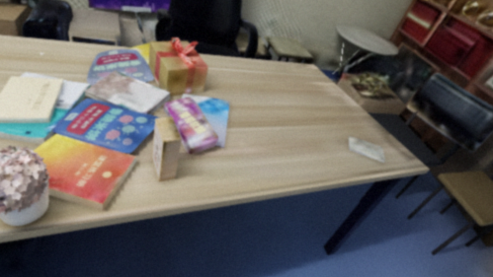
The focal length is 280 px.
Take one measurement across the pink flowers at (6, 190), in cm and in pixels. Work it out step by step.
Actual size ≈ 16.3 cm
Edge pixels: (6, 146), (6, 223)
Apparent size = 223 - 146 = 77 px
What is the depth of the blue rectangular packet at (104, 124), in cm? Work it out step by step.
Actual size ≈ 23.7 cm
Edge pixels: (67, 114), (147, 136)
Apparent size = √((147 - 67)² + (136 - 114)²) = 83 px
Depth = focal length · actual size / apparent size = 280 · 23.7 / 83 = 80.0 cm
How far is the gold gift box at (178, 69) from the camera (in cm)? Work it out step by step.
Actual size ≈ 23.3 cm
Edge pixels: (174, 37), (182, 94)
Apparent size = √((182 - 174)² + (94 - 37)²) = 58 px
Depth = focal length · actual size / apparent size = 280 · 23.3 / 58 = 112.5 cm
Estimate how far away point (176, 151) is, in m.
0.727
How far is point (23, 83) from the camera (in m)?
0.859
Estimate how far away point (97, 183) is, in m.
0.686
